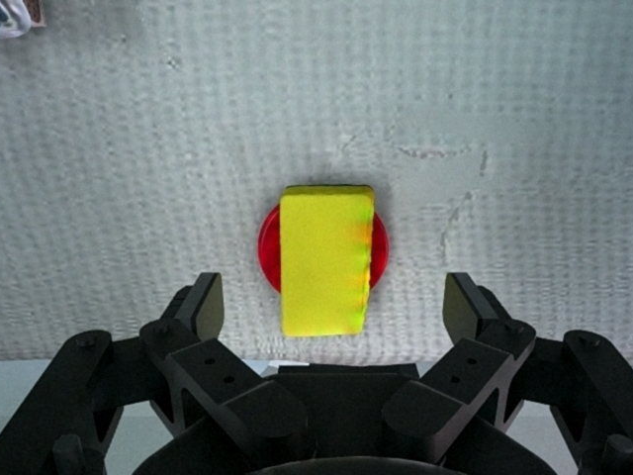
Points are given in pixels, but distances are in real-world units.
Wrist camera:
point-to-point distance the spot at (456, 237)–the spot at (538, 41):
143 mm
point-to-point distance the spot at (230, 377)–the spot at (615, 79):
335 mm
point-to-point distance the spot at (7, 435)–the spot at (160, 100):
267 mm
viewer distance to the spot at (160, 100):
322 mm
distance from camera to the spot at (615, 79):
314 mm
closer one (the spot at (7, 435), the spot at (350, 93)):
the spot at (7, 435)
